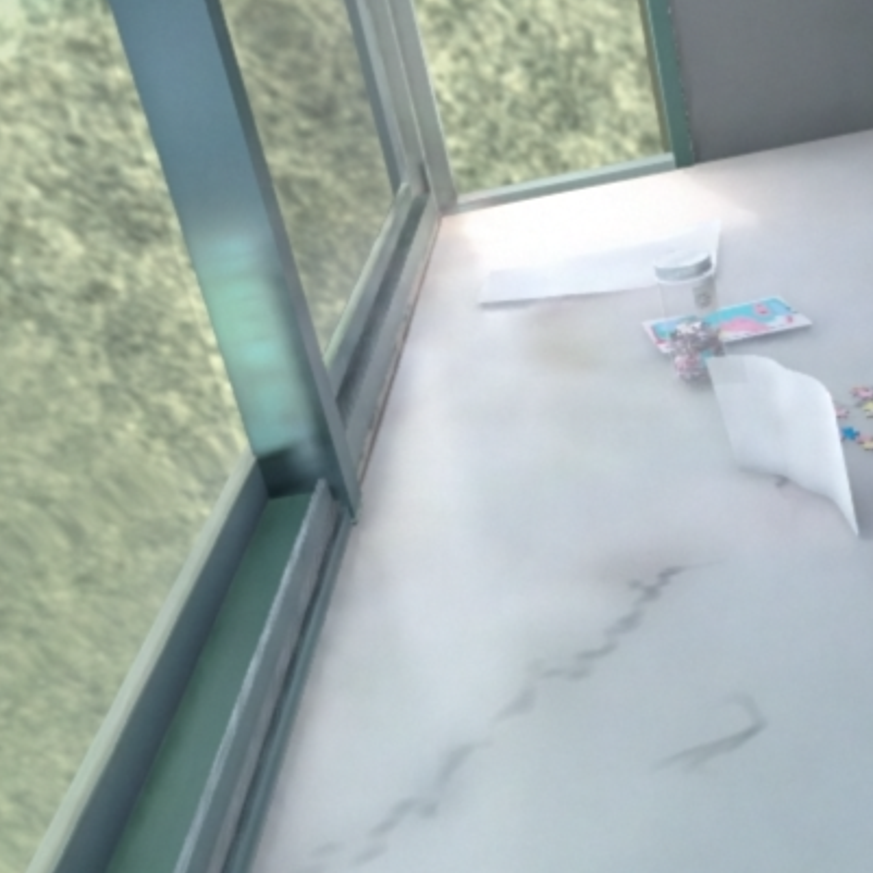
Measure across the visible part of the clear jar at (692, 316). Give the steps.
Real span ≈ 10.8 cm
Edge pixels: (685, 278), (705, 387)
Apparent span = √((705 - 685)² + (387 - 278)²) = 111 px
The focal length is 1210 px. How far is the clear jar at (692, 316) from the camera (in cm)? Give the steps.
Depth = focal length × real span / apparent span = 1210 × 10.8 / 111 = 117.7 cm
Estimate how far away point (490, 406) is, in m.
1.21
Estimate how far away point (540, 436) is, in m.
1.12
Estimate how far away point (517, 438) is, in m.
1.12
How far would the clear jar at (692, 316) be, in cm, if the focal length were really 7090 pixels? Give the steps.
Depth = focal length × real span / apparent span = 7090 × 10.8 / 111 = 689.8 cm
